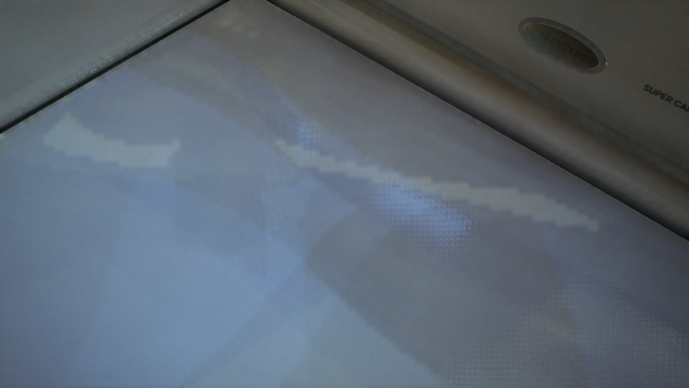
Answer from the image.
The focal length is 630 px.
Operator: Guess how far point (x=603, y=139) is from the lens.
Robot: About 14 in.
Operator: What distance separates point (x=603, y=139) from point (x=492, y=347)?
Robot: About 6 in.
Operator: What's the z-distance of point (x=362, y=184) from the camera?
Robot: About 12 in.
